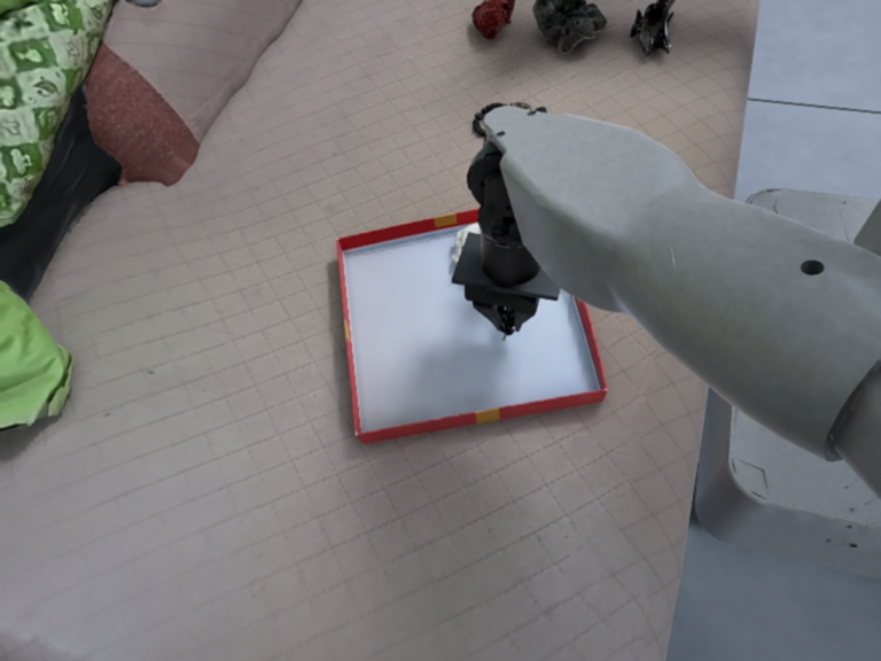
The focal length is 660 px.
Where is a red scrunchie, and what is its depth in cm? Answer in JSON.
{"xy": [482, 14], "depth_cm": 100.4}
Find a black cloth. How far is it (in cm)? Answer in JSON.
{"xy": [64, 194], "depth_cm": 85.7}
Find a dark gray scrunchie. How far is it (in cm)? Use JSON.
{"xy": [560, 15], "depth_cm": 97.7}
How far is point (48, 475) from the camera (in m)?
0.710
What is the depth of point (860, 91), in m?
1.410
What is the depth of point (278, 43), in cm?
111.0
